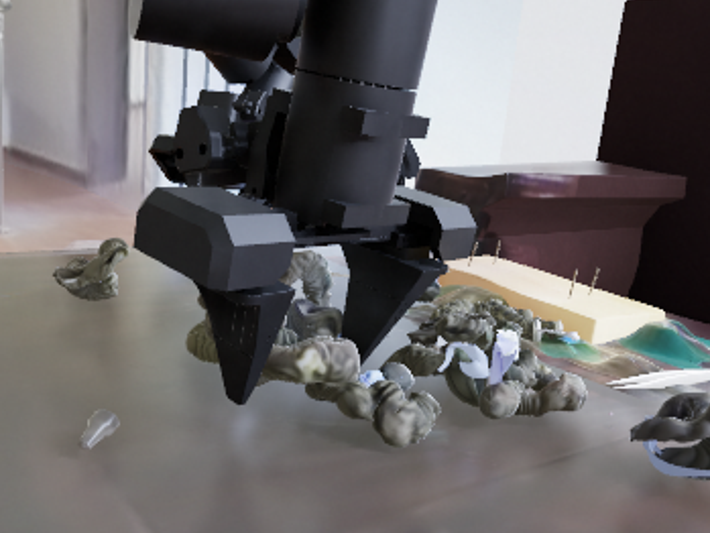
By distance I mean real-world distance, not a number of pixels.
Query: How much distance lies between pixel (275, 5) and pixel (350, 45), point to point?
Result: Best guess: 37 mm.
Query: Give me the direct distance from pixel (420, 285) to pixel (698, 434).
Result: Around 144 mm.
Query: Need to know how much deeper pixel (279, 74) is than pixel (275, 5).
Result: I'd say 506 mm.
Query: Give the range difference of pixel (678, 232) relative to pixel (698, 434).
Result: 1169 mm more distance.
